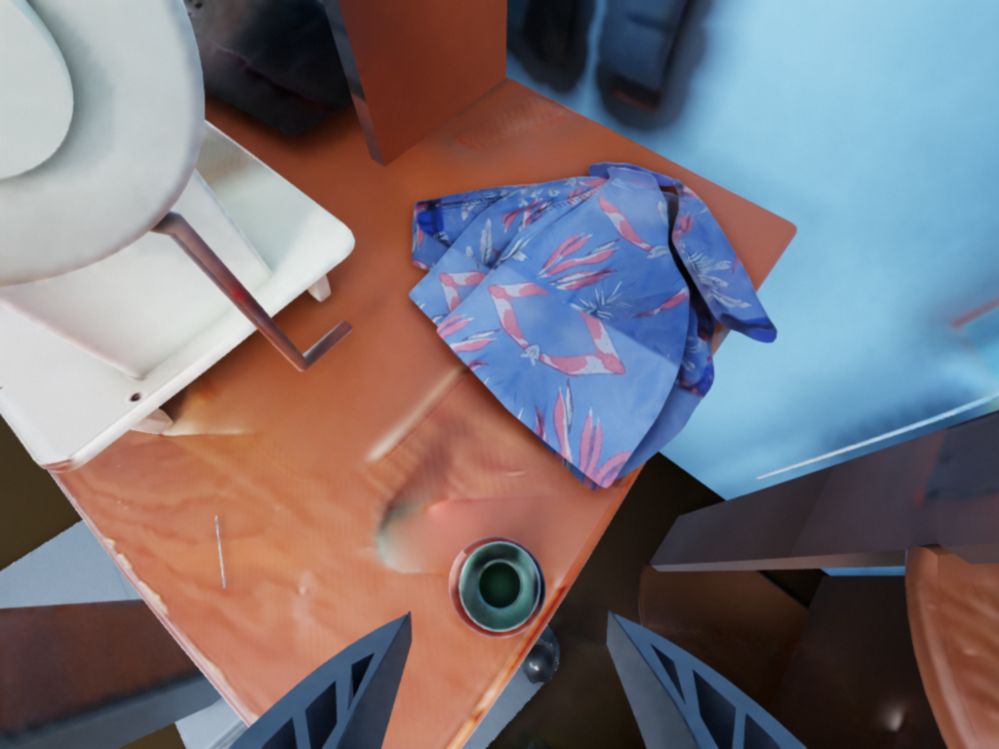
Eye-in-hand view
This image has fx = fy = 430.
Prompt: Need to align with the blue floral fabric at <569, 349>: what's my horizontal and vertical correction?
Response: 1.6 inches right and 2.5 inches up

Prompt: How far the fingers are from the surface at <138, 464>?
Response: 9.6 inches

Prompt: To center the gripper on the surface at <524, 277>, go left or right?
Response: right

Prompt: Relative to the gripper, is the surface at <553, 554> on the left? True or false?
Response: false

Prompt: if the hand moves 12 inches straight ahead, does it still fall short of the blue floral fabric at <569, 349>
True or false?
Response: false

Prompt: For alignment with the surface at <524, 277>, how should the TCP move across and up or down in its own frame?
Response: 0.5 inches right and 4.3 inches up

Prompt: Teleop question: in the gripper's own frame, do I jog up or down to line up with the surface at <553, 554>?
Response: down

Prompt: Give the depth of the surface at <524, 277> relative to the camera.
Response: 11.4 inches

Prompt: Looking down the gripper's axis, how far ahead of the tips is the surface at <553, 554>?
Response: 3.7 inches

